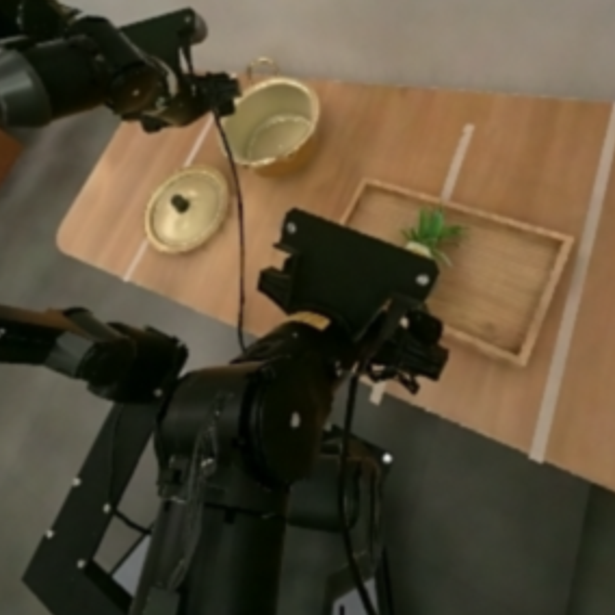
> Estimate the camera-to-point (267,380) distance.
179 mm
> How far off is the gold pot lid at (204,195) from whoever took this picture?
617 mm
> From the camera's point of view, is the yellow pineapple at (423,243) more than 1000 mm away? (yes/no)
no
